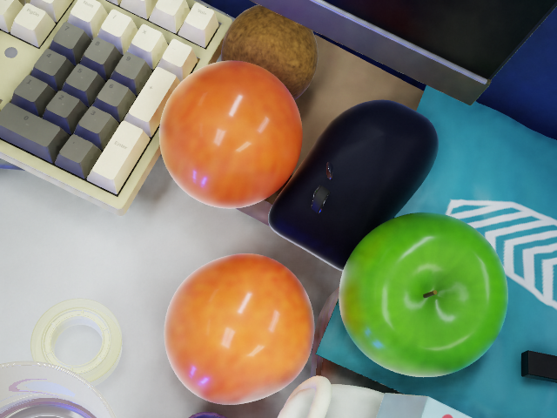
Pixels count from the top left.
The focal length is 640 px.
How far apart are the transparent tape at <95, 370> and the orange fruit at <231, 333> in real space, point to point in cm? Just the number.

8.4

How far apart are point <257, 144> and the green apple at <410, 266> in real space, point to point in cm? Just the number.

9.2

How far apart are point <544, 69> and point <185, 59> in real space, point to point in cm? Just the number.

21.4

